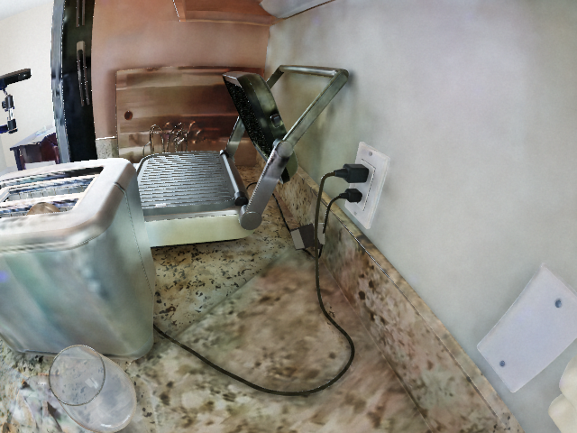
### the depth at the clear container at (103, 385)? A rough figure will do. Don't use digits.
six inches

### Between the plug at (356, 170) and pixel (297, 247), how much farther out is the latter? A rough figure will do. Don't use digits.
five inches

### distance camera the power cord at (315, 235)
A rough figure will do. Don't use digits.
fifteen inches

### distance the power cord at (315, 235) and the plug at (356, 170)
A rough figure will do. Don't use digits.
four inches

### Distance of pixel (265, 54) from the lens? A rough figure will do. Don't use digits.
thirty inches

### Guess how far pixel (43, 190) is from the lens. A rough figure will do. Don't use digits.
ten inches

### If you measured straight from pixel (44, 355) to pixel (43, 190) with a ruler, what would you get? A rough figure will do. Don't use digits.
nine inches

